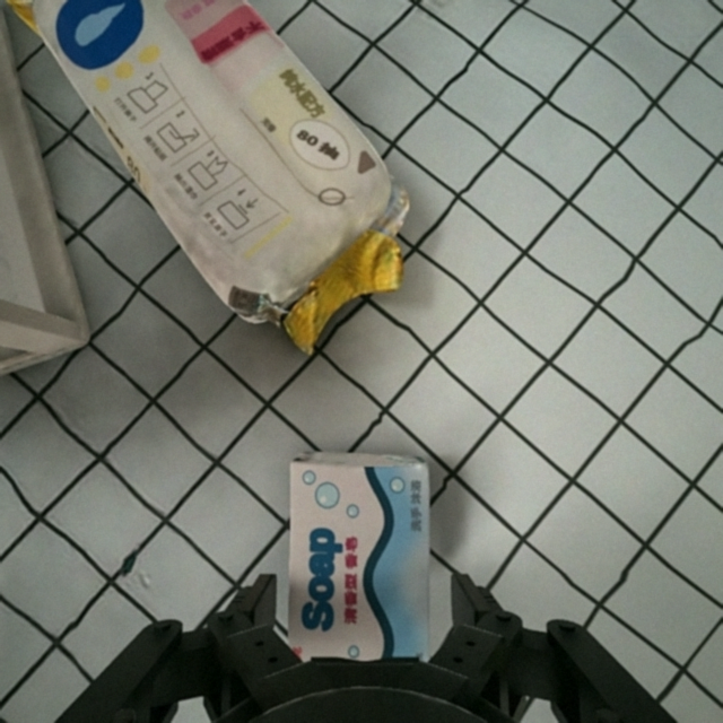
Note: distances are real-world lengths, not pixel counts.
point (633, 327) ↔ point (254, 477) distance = 21.5 centimetres
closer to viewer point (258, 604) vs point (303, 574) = point (258, 604)
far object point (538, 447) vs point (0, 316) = point (538, 447)
